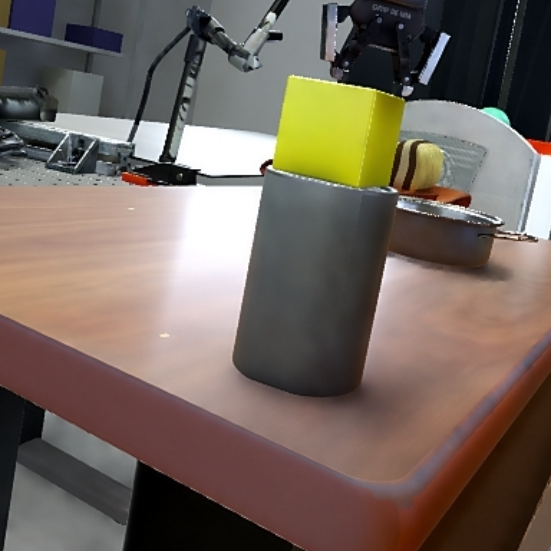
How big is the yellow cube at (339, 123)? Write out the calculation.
Actual size ≈ 2.9 cm
Opposite edges: (328, 182), (347, 84)
Size in the image = √((347 − 328)² + (182 − 84)²) = 100 px
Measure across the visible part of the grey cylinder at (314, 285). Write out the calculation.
Actual size ≈ 4.1 cm
Opposite edges: (246, 273), (378, 297)
Size in the image = √((378 − 246)² + (297 − 273)²) = 134 px
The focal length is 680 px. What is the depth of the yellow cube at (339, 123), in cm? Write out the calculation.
Depth = focal length × actual size ÷ size in the image = 680 × 2.9 ÷ 100 = 19.7 cm
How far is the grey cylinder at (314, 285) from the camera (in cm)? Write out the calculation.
Depth = focal length × actual size ÷ size in the image = 680 × 4.1 ÷ 134 = 20.8 cm
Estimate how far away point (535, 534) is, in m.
0.117
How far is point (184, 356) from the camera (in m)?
0.216
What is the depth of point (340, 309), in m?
0.201
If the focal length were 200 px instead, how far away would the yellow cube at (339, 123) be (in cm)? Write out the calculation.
Depth = focal length × actual size ÷ size in the image = 200 × 2.9 ÷ 100 = 5.8 cm
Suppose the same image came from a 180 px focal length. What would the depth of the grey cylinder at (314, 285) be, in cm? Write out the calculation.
Depth = focal length × actual size ÷ size in the image = 180 × 4.1 ÷ 134 = 5.5 cm
